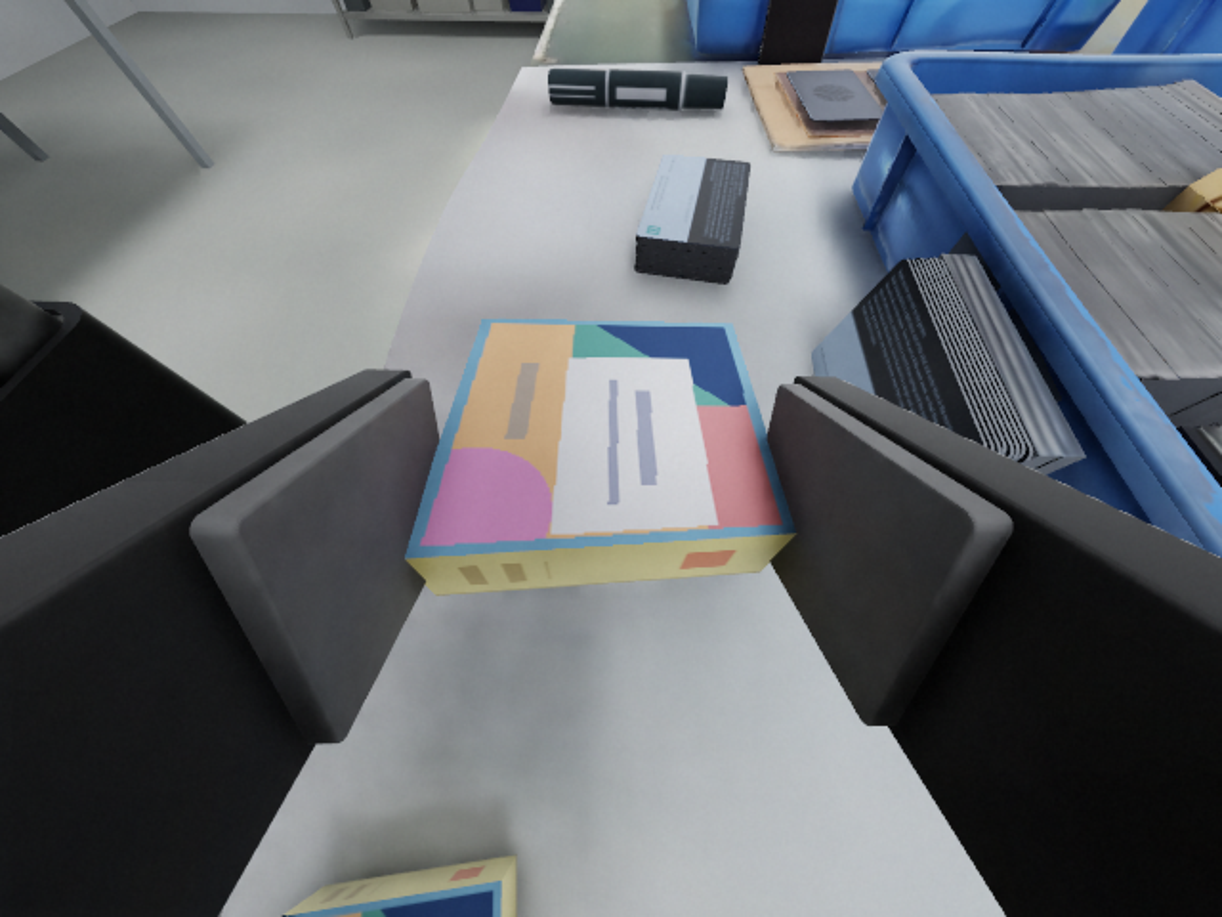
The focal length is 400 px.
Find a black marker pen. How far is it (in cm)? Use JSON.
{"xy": [713, 90], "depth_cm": 30.8}
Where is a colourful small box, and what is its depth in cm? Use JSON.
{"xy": [568, 505], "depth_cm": 5.7}
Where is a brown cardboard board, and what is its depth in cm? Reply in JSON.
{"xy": [785, 127], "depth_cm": 29.6}
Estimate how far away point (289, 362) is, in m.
1.234
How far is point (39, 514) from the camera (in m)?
0.202
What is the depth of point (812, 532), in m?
0.052
